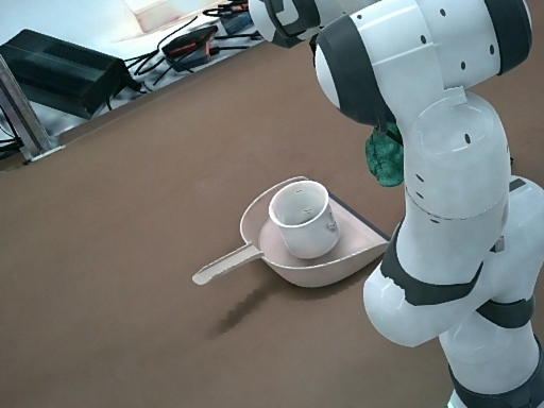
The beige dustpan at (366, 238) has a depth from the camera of 2.21 m.
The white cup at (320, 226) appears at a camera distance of 2.18 m.
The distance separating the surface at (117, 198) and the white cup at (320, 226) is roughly 0.44 m.
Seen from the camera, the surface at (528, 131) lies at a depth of 2.26 m.
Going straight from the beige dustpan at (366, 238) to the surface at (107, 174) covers 0.53 m.
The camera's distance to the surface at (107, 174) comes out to 2.50 m.
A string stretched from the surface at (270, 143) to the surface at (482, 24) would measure 1.07 m.
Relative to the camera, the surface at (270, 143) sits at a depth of 2.43 m.
